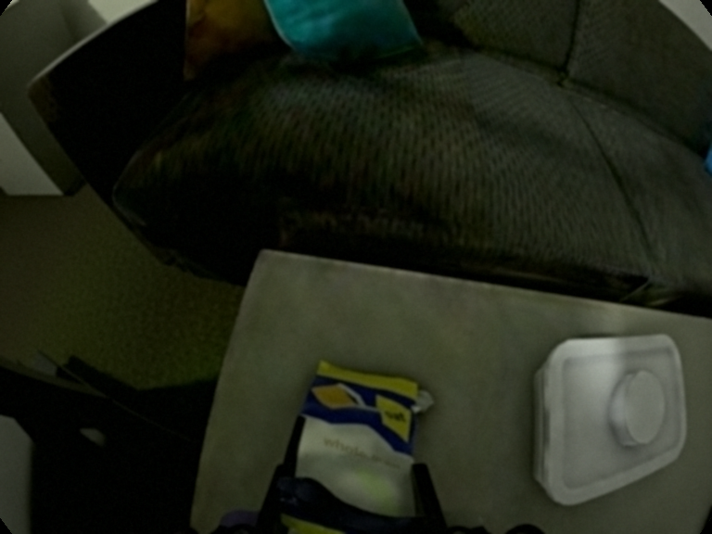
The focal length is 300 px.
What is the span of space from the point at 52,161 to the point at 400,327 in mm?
1473

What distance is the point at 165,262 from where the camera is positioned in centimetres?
61.3

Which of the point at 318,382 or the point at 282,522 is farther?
the point at 318,382

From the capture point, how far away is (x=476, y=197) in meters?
0.293

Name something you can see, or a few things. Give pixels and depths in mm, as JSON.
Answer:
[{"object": "white container", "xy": [599, 411], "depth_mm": 128}, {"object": "blue yellow wrapper", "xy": [359, 433], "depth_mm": 116}]

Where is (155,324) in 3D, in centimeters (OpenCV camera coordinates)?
(-51.2, 14.8, 63.8)

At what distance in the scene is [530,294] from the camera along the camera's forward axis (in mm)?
204

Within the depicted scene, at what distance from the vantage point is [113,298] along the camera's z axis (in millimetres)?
667

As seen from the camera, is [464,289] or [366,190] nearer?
[464,289]

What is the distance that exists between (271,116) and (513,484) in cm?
42.4

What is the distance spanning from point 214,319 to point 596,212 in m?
0.773

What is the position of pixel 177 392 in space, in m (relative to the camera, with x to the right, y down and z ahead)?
(-0.409, 0.288, 0.563)

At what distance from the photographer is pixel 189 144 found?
316 mm

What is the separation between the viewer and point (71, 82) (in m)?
0.207

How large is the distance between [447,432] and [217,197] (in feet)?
1.053

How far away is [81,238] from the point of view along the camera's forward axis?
0.772 metres

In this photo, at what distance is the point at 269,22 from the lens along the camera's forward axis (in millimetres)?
383
